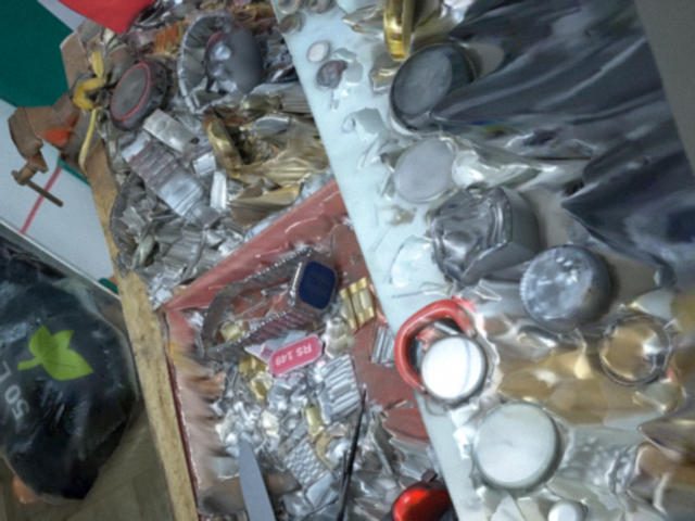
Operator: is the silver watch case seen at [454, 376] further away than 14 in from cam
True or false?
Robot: True
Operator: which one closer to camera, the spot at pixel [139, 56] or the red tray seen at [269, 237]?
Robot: The red tray seen at [269, 237]
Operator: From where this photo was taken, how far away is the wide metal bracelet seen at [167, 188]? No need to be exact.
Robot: 36 in
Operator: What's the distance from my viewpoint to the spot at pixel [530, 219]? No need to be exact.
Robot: 26 in
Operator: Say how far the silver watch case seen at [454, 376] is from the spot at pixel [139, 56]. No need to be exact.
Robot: 18 in
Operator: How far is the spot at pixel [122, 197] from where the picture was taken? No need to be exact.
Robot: 38 in
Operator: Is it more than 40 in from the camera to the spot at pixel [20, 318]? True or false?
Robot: True
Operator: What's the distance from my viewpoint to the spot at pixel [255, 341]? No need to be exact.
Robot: 33 in
